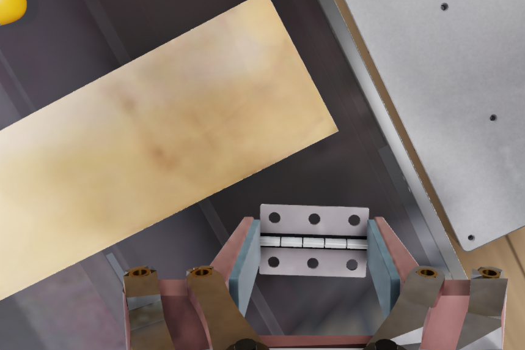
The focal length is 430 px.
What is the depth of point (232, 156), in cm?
22.7
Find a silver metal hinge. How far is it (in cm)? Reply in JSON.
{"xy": [321, 241], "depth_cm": 19.4}
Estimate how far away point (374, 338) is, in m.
0.095
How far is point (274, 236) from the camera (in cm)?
19.6
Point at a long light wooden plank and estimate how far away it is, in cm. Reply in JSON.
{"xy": [255, 83], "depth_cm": 22.1}
